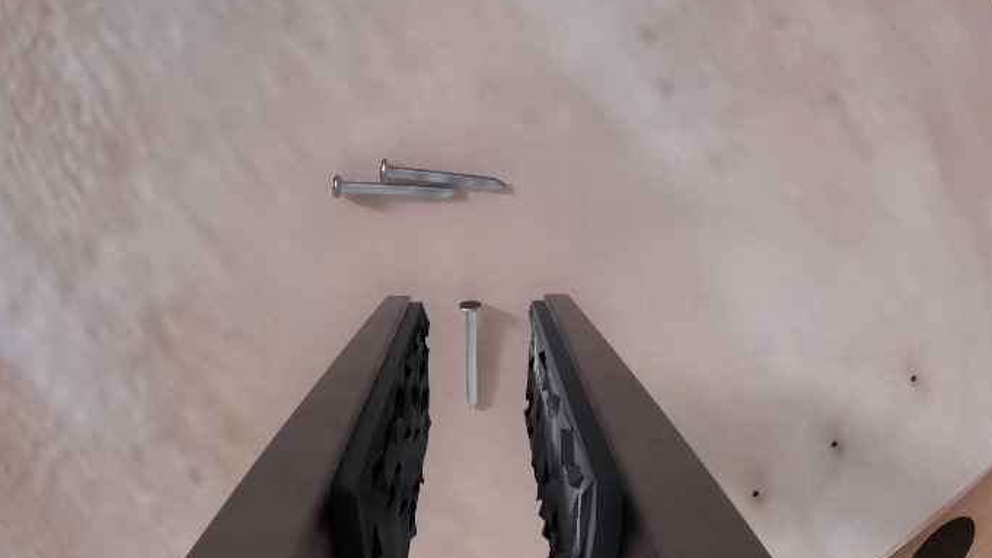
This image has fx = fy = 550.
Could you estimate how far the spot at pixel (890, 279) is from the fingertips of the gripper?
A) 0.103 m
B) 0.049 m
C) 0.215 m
A)
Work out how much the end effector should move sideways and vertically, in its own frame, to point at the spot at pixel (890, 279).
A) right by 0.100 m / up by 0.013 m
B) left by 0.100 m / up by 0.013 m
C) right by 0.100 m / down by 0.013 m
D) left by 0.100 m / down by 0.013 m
A)
